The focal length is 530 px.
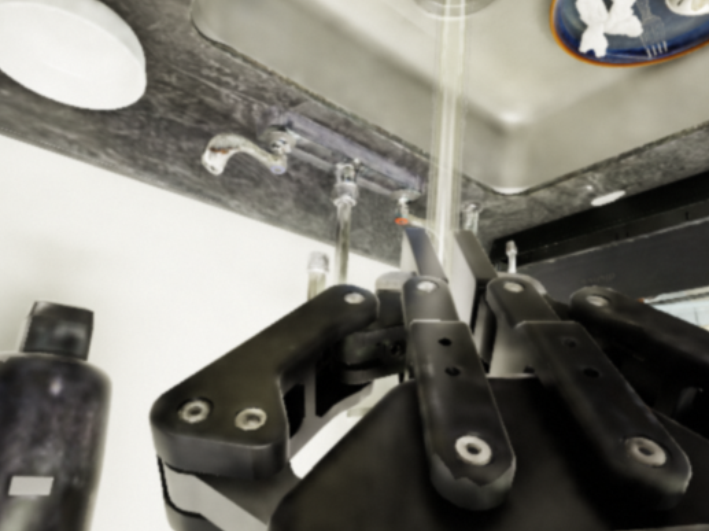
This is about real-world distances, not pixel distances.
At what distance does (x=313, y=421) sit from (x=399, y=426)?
3.2 centimetres

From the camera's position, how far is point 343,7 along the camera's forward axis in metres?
0.641

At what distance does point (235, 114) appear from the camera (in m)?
0.630

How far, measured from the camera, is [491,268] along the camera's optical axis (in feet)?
0.476

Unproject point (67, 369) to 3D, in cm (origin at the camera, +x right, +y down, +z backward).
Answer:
(-22.1, 8.0, -40.3)

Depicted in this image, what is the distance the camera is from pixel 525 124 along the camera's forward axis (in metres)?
0.822

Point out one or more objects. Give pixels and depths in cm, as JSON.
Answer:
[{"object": "faucet handle", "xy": [214, 161], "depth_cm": 54.1}, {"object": "crumpled paper napkin", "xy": [621, 22], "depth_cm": 62.2}, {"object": "white bowl", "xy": [96, 66], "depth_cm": 53.7}]

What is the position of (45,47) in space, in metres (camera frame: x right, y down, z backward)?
(-0.302, -0.213, -0.514)

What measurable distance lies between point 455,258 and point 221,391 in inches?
3.60

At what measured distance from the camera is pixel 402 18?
2.187 ft

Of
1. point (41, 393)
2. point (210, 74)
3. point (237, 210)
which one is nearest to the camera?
point (41, 393)

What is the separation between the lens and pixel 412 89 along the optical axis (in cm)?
71.8

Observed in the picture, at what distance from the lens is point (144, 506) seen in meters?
0.512

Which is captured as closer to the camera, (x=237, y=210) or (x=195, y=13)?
(x=195, y=13)

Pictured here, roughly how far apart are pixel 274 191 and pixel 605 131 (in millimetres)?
449

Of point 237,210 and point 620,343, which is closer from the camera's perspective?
point 620,343

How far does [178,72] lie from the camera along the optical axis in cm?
56.2

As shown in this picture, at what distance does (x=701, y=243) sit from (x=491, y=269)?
2.191 ft
